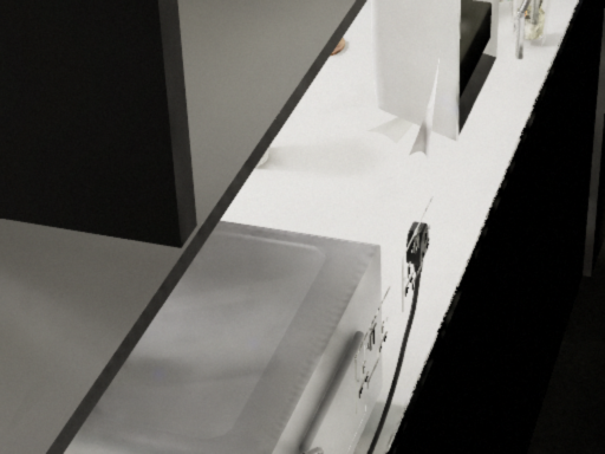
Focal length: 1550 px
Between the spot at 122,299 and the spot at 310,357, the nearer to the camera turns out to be the spot at 122,299.
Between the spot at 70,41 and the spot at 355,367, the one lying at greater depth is the spot at 355,367.
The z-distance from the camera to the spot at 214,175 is 4 feet.
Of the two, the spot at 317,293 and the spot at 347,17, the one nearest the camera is the spot at 347,17.
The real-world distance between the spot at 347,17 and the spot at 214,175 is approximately 1 foot.
